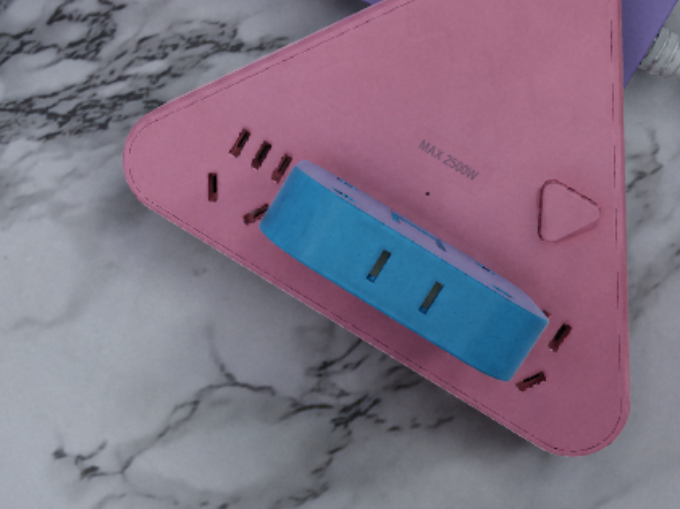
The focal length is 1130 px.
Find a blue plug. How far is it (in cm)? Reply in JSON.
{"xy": [417, 270], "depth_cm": 23.5}
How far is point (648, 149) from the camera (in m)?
0.336
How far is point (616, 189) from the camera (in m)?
0.279
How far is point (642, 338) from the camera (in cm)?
32.9
